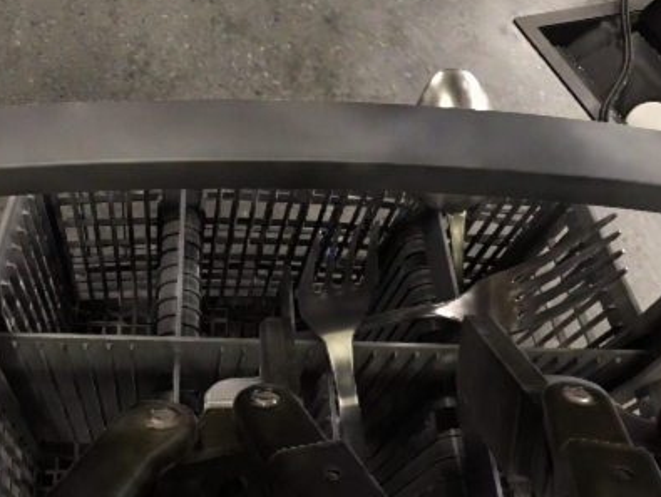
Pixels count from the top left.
Distance between the silver fork at <345, 307> and the polished fork at <502, 307> please
Use millimeters. Format: JSON
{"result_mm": 61}
Distance to the black power cord at <603, 117> exceeds distance to the polished fork at <502, 307> by how much? Use millimeters. Format: JSON
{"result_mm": 247}
Camera-to-silver fork at <345, 307> range? Use millimeters. Format: JSON
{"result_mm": 208}
I need to know if the surface at <0, 235> is closer than 100 mm to the camera. Format: JSON
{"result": false}
Depth of the surface at <348, 370> from the viewer? Use millimeters. Format: JSON
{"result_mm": 217}
Tell me the distance between the black power cord at <603, 117> and the surface at <348, 370>. Use millimeters. Format: JSON
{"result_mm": 345}
